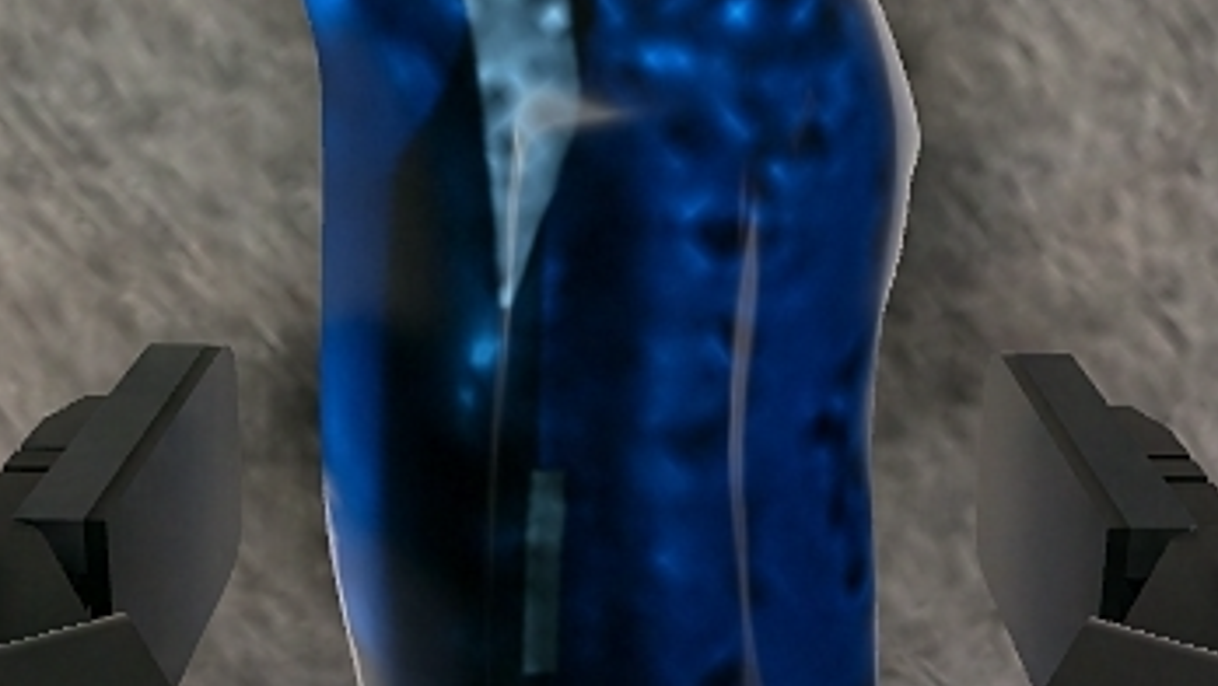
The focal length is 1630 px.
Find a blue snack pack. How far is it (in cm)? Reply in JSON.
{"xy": [638, 211], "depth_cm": 12.5}
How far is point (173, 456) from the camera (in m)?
0.13
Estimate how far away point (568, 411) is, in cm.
12.8
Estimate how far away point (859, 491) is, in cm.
13.8
